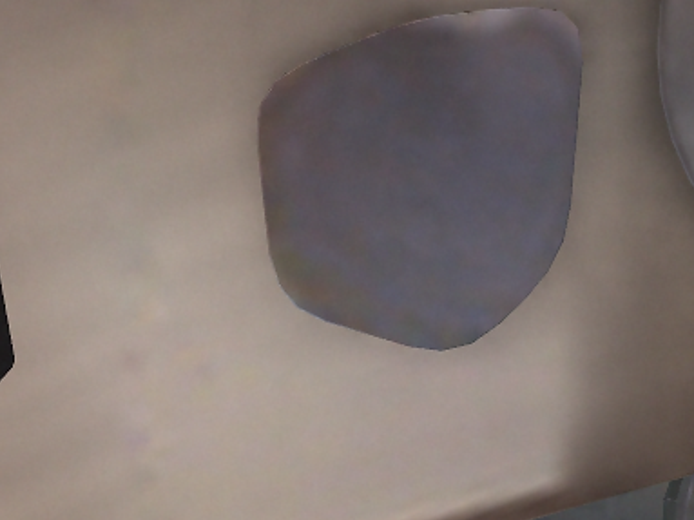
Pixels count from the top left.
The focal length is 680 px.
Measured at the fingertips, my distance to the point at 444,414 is 8.7 centimetres.
